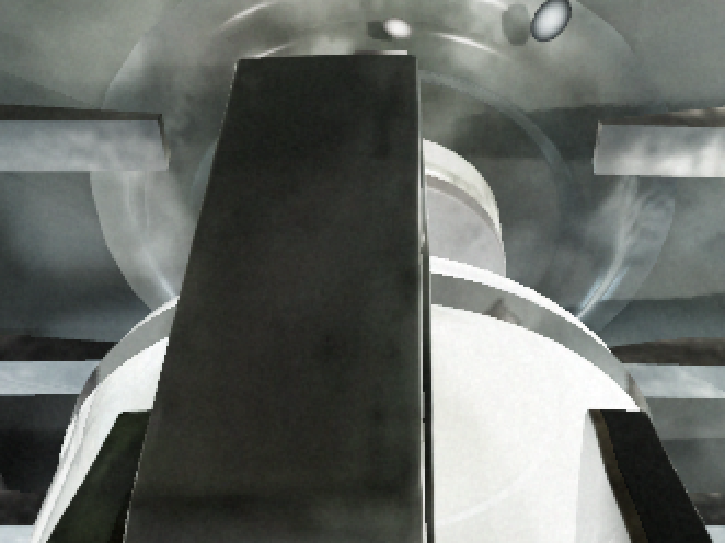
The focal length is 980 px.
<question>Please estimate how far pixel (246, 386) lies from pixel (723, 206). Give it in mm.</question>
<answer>181 mm</answer>
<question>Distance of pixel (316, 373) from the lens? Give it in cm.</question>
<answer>9.3 cm</answer>
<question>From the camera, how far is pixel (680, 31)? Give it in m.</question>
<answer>0.208 m</answer>
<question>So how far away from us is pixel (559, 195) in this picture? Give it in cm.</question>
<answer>23.3 cm</answer>
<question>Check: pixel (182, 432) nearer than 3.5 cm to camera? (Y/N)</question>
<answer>N</answer>
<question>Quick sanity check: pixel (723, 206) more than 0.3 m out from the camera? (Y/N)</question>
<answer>N</answer>
